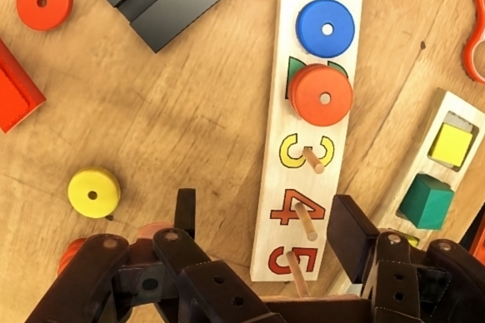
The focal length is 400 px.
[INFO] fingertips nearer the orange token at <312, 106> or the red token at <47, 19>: orange token
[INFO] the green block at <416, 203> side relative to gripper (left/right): right
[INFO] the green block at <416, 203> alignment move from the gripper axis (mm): right: 134 and down: 42
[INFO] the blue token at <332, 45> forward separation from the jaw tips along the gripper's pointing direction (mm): 81
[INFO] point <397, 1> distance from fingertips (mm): 182
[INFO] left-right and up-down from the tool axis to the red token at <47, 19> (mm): left: 120 and up: 82
